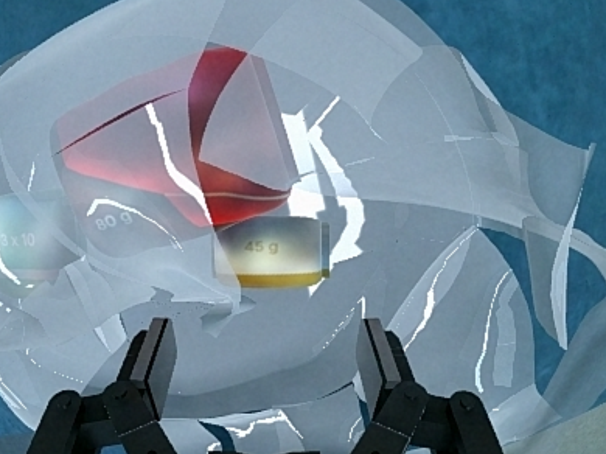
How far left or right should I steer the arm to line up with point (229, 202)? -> Left: 1.5 cm.
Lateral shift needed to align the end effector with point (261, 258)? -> Left: 0.2 cm.
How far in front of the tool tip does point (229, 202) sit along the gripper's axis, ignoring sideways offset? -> 2.5 cm.
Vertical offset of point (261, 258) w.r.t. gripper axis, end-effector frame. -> Up: 1.9 cm.
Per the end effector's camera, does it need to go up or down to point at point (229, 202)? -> Up.
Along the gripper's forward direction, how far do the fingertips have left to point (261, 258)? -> 2.9 cm.
